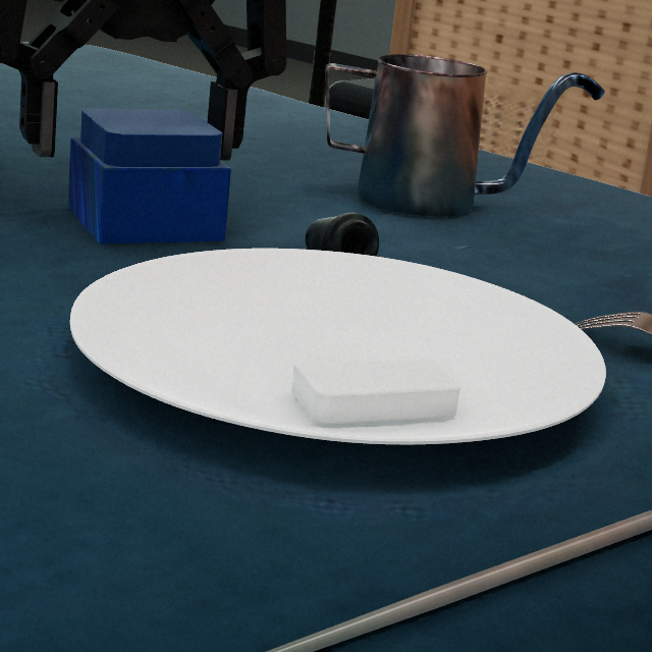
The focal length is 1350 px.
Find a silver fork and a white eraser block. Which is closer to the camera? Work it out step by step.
Silver fork: pixel (642, 318), depth ≈ 58.7 cm
White eraser block: pixel (415, 391), depth ≈ 48.4 cm
Compare the depths: 48.4 < 58.7
Closer: white eraser block
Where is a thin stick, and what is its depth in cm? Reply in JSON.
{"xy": [367, 619], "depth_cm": 35.6}
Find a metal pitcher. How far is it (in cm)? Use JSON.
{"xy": [438, 148], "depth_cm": 76.0}
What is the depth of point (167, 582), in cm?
37.2
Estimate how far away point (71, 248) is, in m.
0.649
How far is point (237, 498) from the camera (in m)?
0.423
